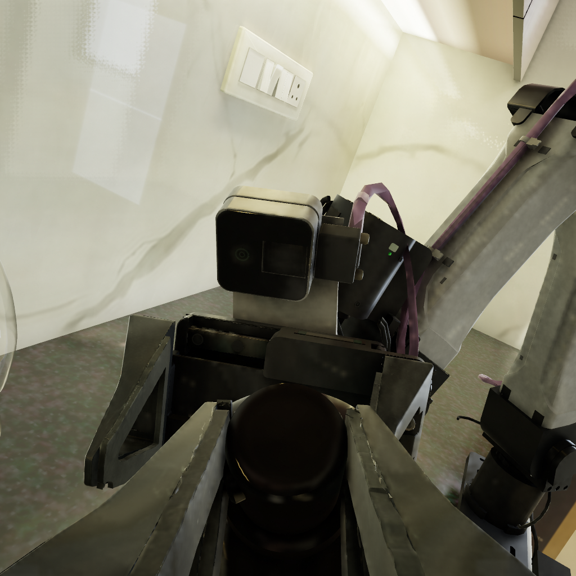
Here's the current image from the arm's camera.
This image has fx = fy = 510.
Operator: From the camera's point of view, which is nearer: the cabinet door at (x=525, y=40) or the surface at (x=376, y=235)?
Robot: The surface at (x=376, y=235).
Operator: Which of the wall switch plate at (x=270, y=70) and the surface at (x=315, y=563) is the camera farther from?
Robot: The wall switch plate at (x=270, y=70).
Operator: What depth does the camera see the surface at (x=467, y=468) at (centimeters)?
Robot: 60.5 centimeters.
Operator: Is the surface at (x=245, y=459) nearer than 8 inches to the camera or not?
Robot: Yes.
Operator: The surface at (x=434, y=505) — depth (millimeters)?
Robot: 62 millimeters.
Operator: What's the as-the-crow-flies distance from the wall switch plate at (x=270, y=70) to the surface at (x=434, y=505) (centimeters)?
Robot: 79.1 centimeters.
